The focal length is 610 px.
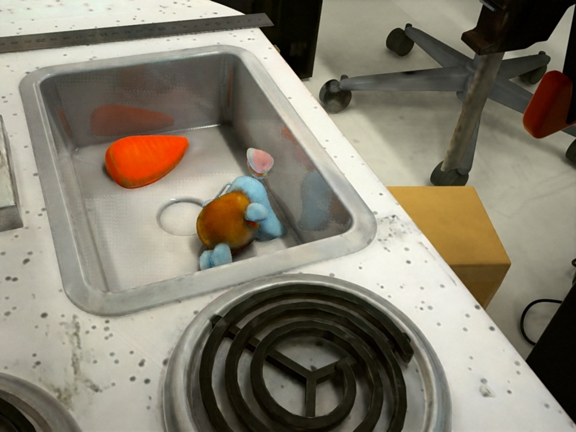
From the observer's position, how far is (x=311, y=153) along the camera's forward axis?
16.58 inches

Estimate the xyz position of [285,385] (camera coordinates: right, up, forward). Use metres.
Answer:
(-0.001, -0.079, 0.284)

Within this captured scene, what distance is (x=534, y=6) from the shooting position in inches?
15.43

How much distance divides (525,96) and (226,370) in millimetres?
1289

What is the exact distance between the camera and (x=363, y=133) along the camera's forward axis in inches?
56.23

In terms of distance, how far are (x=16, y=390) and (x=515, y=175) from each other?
1.277 m

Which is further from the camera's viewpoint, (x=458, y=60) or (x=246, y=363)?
(x=458, y=60)

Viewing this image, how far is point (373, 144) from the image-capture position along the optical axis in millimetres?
1401

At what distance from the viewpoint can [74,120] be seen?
491 millimetres

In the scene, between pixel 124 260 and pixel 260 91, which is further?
pixel 260 91

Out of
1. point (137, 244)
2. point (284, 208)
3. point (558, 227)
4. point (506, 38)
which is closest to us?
point (506, 38)

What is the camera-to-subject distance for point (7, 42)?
0.492m

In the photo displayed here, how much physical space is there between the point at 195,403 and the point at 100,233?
205 millimetres

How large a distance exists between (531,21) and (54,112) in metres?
0.354

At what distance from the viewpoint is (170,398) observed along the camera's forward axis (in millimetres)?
270

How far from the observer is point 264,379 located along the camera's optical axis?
28.5 centimetres

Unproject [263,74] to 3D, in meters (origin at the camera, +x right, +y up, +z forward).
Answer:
(-0.020, 0.115, 0.493)

